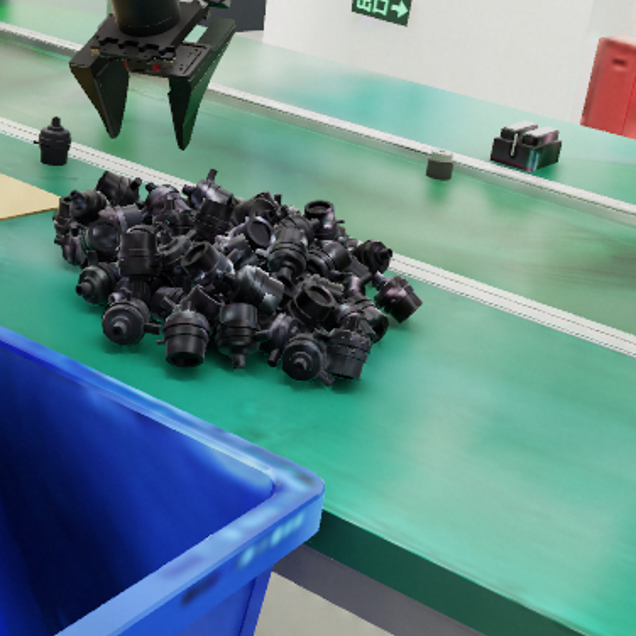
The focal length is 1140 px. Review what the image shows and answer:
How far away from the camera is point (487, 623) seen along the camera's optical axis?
63.6 cm

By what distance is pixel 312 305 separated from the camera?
87.5cm

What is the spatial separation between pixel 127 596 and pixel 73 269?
0.480 meters

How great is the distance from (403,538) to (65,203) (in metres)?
0.483

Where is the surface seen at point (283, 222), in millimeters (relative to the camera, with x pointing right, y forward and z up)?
(-30, 996, 84)

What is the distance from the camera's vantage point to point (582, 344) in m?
0.981

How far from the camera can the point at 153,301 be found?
0.888 metres

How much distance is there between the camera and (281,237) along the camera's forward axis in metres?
0.935

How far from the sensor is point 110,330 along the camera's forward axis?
83.9cm

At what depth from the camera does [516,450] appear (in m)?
0.784

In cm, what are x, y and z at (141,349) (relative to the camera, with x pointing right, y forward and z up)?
(-13.1, 85.2, -2.3)

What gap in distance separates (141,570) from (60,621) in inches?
3.76

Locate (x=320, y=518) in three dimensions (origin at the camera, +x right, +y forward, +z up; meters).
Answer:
(0.002, 0.674, -0.118)

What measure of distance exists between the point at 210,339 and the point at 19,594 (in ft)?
0.760

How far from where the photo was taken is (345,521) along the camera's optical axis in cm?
67.5

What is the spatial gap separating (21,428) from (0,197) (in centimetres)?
40.0

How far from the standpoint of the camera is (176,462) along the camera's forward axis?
0.711m
